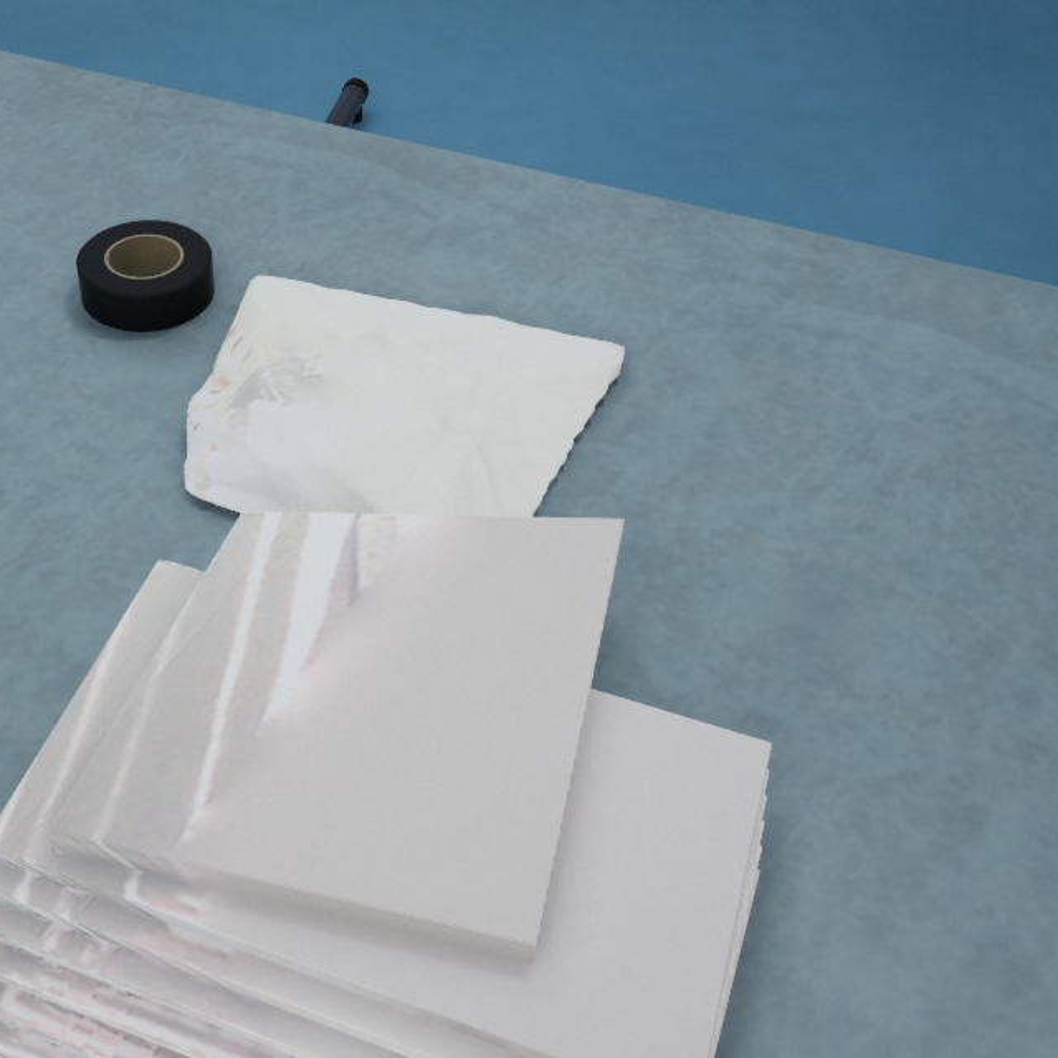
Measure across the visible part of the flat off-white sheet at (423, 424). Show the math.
Actual size ~ 15.0 cm
Edges: (205, 384), (568, 451)
Size in the image = sqrt((568 - 205)**2 + (451 - 384)**2) = 369 px
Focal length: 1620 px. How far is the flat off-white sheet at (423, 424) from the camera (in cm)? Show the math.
Depth = focal length * actual size / size in the image = 1620 * 15.0 / 369 = 65.9 cm
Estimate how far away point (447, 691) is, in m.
0.474
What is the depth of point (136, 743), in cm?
46.1
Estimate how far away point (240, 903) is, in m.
0.433
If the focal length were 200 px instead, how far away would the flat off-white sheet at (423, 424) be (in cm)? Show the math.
Depth = focal length * actual size / size in the image = 200 * 15.0 / 369 = 8.1 cm
